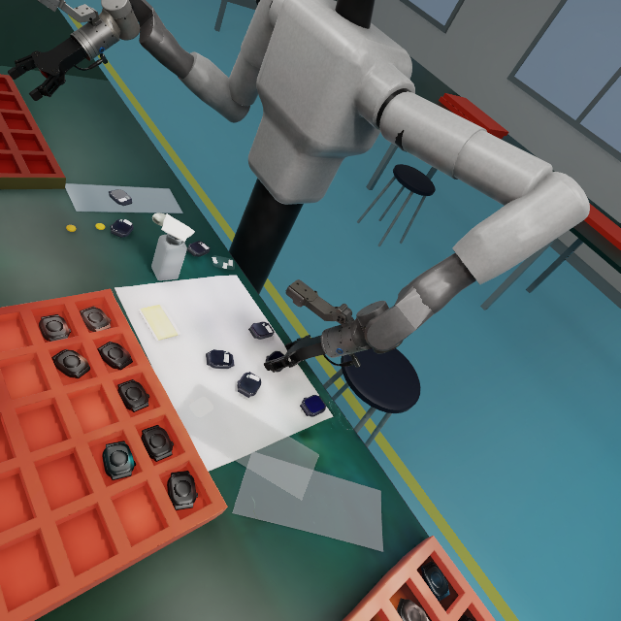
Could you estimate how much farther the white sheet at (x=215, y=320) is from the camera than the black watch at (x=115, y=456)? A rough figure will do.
approximately 33 centimetres
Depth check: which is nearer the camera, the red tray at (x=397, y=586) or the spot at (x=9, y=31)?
the red tray at (x=397, y=586)
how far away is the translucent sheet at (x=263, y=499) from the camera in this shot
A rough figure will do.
approximately 77 centimetres
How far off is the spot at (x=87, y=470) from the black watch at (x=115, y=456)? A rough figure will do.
approximately 4 centimetres
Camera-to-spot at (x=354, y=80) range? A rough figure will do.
approximately 83 centimetres
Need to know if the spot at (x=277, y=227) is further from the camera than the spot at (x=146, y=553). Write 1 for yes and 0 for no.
1
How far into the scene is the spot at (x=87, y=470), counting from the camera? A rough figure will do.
approximately 63 centimetres
